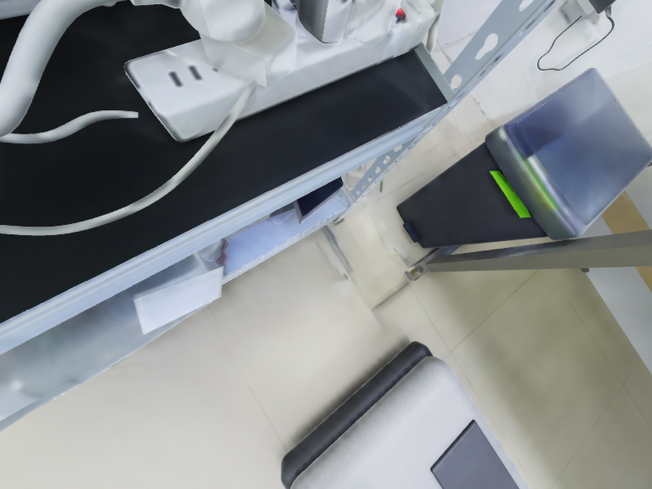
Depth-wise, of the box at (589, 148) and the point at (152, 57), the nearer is the point at (152, 57).
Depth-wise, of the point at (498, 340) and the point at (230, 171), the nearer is the point at (230, 171).
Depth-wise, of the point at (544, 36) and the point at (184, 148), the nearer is the point at (184, 148).
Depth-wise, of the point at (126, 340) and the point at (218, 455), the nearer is the point at (126, 340).
